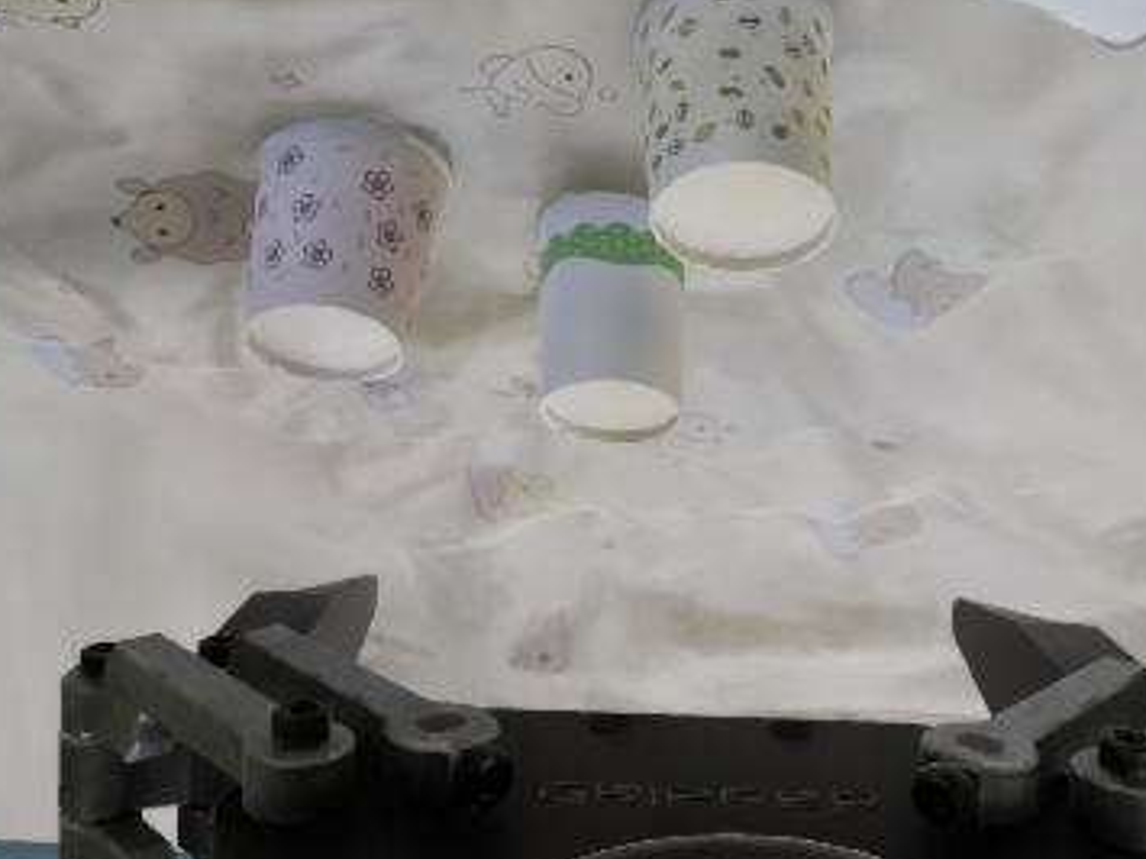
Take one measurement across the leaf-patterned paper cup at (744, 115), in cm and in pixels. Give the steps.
Real span ≈ 5.4 cm
Edges: (642, 119), (832, 113)
Apparent span = √((832 − 642)² + (119 − 113)²) = 190 px
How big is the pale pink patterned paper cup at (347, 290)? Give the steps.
Real span ≈ 9.4 cm
Edges: (343, 384), (356, 119)
Apparent span = √((356 − 343)² + (384 − 119)²) = 265 px
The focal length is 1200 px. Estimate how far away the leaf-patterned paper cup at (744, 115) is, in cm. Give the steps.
Distance from the camera = focal length × real span / apparent span = 1200 × 5.4 / 190 = 34.1 cm
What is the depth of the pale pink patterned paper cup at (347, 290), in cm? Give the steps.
Distance from the camera = focal length × real span / apparent span = 1200 × 9.4 / 265 = 42.6 cm
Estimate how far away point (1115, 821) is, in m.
0.11
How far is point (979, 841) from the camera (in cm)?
11.0
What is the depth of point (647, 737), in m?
0.13
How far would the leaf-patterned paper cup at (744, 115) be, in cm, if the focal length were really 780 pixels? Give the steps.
Distance from the camera = focal length × real span / apparent span = 780 × 5.4 / 190 = 22.2 cm
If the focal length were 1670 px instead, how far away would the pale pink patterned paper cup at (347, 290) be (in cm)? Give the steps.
Distance from the camera = focal length × real span / apparent span = 1670 × 9.4 / 265 = 59.2 cm
